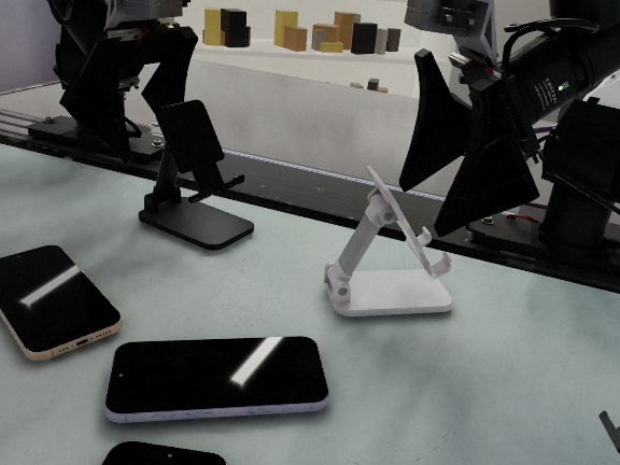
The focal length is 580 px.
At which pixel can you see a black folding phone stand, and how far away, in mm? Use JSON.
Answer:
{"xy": [189, 143], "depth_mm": 580}

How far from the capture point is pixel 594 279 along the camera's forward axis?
1.908 ft

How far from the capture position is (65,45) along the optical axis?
2.312 ft

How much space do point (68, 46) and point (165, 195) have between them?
9.32 inches

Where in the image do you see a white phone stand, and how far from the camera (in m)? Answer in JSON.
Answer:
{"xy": [399, 297], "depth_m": 0.514}

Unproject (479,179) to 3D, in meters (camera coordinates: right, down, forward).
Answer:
(0.128, -0.040, 0.436)

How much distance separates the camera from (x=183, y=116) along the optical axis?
0.58m

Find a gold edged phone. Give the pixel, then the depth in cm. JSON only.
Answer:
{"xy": [48, 323], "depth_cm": 44.3}

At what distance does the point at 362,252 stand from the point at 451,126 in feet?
0.46

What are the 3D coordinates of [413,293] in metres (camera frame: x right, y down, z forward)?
(0.094, 0.055, 0.522)

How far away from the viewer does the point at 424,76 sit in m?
0.49

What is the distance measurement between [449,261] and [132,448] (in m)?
0.28

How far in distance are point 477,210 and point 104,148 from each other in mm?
517

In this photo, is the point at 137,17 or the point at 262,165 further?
the point at 262,165

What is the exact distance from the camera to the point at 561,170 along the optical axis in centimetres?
56.5

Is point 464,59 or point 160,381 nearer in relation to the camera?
point 160,381

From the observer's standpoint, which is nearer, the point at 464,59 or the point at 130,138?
the point at 464,59

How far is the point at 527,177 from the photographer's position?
16.62 inches

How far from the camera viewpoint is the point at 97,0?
0.56 meters

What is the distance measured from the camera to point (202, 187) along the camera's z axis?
581 mm
